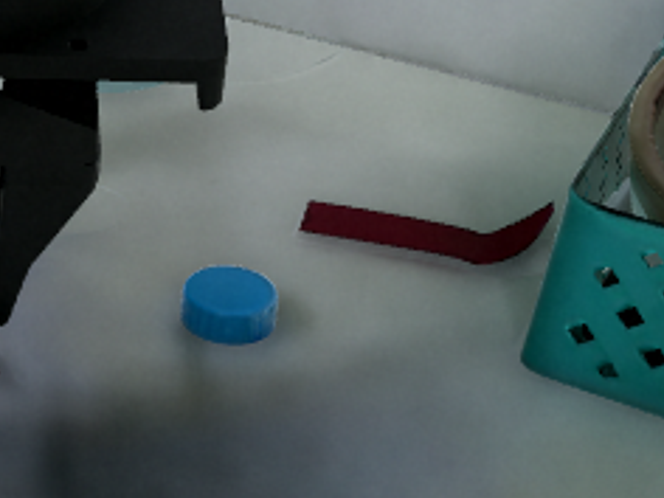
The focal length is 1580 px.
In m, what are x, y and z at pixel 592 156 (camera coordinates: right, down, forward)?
(0.079, -0.028, 0.491)

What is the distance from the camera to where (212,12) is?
33.7 cm

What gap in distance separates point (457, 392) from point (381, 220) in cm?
9.7

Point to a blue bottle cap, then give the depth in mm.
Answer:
[232,322], 486 mm

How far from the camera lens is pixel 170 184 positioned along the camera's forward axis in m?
0.57

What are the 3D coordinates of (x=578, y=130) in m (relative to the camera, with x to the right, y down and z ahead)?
(0.100, -0.048, 0.653)

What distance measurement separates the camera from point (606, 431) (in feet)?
1.56

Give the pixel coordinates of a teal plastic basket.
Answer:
(603,232)

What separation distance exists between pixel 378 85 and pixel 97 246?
181 millimetres

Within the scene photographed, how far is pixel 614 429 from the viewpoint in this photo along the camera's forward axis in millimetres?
479

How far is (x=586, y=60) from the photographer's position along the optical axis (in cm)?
66.3

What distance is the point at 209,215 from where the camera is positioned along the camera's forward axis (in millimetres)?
557

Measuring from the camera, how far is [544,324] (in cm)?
48.9

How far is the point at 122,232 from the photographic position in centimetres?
54.0

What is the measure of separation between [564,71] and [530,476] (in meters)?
0.26
